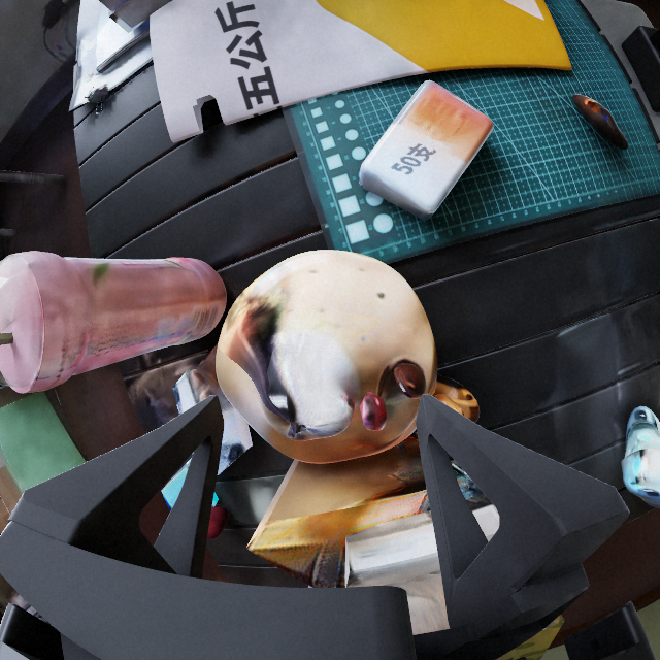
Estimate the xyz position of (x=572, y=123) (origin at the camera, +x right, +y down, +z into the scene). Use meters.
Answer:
(0.181, -0.154, 0.174)

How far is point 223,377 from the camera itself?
170 millimetres

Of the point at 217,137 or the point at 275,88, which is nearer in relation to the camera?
the point at 275,88

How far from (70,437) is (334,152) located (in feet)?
4.32

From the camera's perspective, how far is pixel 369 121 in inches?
8.09

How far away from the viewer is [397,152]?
0.587 ft

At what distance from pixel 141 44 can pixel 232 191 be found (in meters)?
0.23

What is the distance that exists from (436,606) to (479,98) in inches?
12.13

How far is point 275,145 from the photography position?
8.81 inches

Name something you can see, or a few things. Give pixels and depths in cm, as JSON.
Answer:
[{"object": "white orange box", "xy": [420, 133], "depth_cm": 17.4}, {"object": "pink bottle", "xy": [94, 328], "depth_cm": 12.3}, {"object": "glossy cream teardrop ornament", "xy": [310, 390], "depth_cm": 10.3}]

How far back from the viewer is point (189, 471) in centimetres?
9.6

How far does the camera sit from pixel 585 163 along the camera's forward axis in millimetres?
178

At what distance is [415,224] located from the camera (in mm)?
212

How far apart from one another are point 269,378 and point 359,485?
0.11 meters

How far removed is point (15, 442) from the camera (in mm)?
730

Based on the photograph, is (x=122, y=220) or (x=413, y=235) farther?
(x=122, y=220)

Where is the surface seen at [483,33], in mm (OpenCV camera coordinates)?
(113, -219, 164)

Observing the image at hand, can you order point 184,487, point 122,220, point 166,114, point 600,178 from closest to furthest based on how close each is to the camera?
point 184,487 → point 600,178 → point 166,114 → point 122,220
